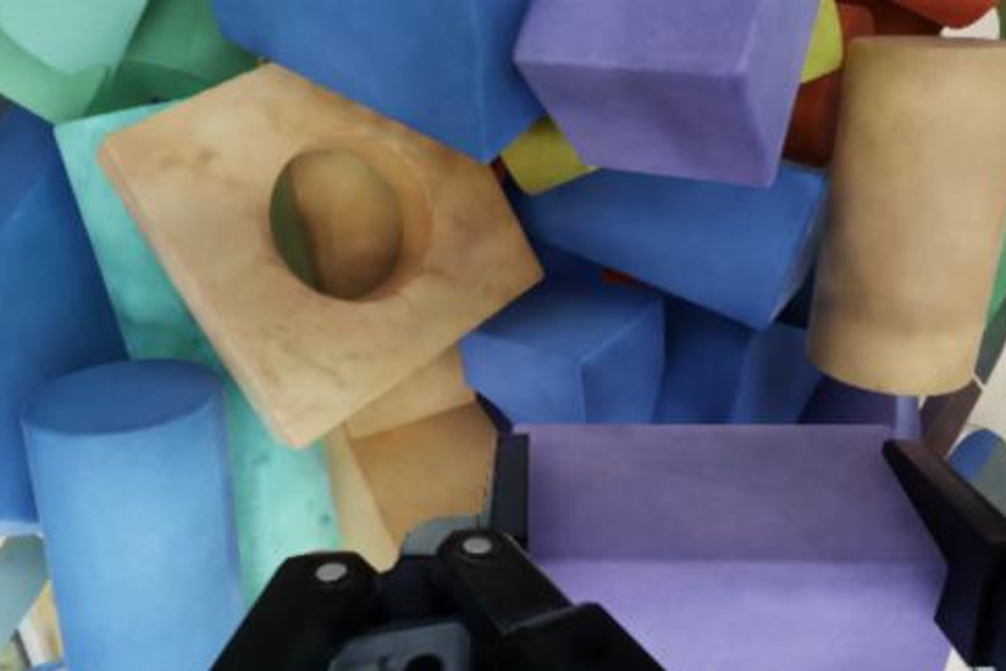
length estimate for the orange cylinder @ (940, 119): 7.7cm
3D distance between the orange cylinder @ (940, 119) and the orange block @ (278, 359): 14.4cm
